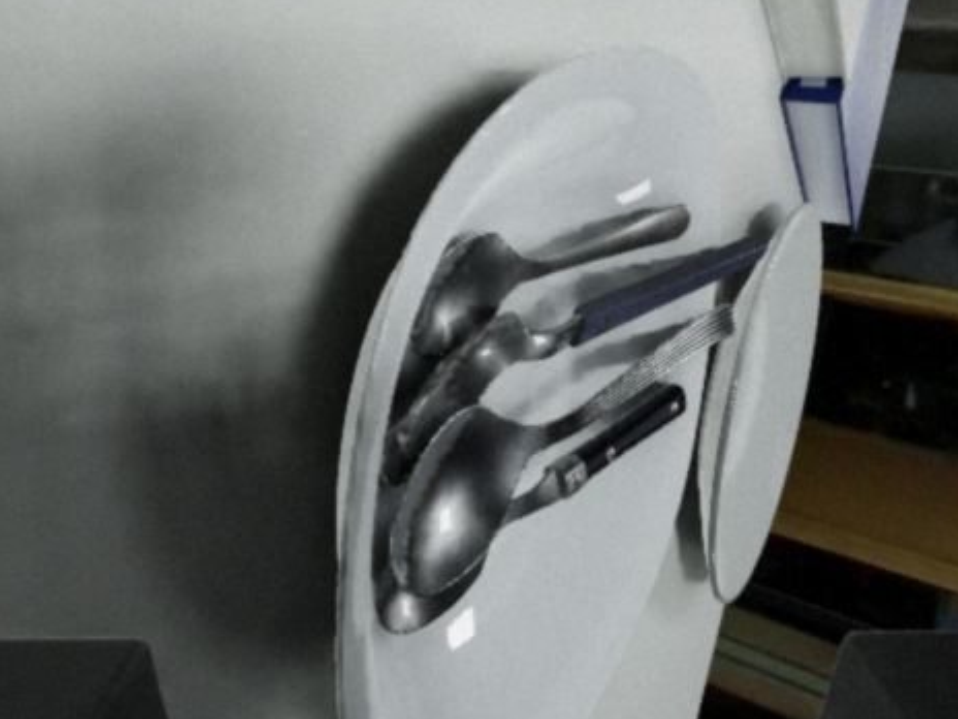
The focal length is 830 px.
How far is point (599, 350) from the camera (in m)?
0.306
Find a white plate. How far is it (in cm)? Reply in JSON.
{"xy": [738, 445], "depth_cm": 57.7}
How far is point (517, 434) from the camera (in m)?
0.238
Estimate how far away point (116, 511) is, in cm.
14.3
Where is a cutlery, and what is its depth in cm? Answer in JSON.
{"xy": [560, 472], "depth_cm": 25.1}
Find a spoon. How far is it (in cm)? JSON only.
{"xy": [467, 517], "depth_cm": 22.6}
